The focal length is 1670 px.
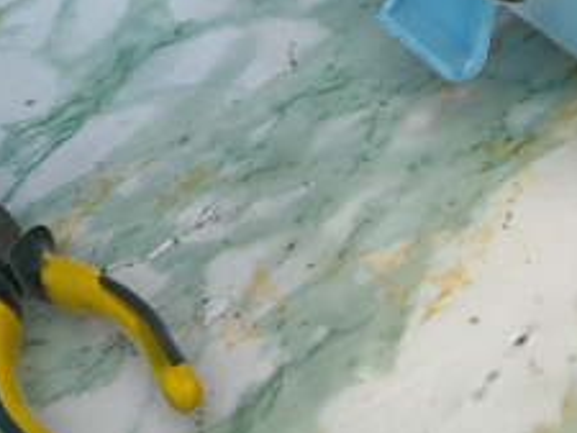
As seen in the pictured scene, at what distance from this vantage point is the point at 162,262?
1.687 feet

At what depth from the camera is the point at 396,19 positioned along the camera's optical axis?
53.0cm

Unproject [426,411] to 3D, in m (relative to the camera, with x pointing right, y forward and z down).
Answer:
(0.037, 0.441, 0.052)

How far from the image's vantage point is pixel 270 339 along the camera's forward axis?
1.565 feet

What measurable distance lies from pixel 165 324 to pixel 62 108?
13.2 cm

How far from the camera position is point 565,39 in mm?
515

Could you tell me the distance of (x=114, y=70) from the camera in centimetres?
59.2

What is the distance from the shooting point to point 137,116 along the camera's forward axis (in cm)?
56.9

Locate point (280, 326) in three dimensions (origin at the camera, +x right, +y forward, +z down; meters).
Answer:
(-0.002, 0.479, 0.032)

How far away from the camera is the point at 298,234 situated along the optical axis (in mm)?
504

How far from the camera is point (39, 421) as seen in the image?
483 mm

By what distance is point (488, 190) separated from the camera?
49.1cm

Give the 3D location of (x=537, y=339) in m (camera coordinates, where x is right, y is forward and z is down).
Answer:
(0.067, 0.446, 0.033)
